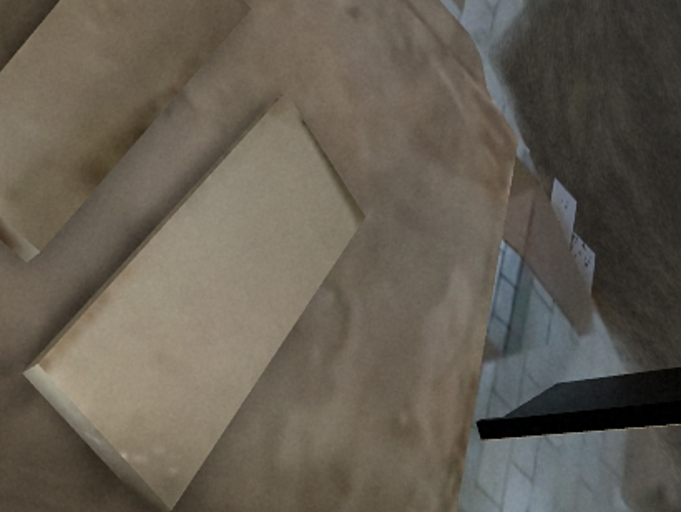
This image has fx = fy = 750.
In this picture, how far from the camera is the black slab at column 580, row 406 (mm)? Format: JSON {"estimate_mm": 1708}
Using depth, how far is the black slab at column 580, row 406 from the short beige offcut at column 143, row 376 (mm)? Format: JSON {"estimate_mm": 1575}
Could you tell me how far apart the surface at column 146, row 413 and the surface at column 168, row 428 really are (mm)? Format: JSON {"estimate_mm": 11}
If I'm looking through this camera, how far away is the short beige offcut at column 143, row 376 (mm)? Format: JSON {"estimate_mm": 291}
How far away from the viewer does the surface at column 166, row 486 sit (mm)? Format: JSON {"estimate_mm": 284}
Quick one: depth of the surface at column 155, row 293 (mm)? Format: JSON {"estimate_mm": 305}
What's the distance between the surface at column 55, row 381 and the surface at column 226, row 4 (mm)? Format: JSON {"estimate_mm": 211}
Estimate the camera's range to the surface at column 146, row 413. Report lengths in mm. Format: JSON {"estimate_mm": 287}
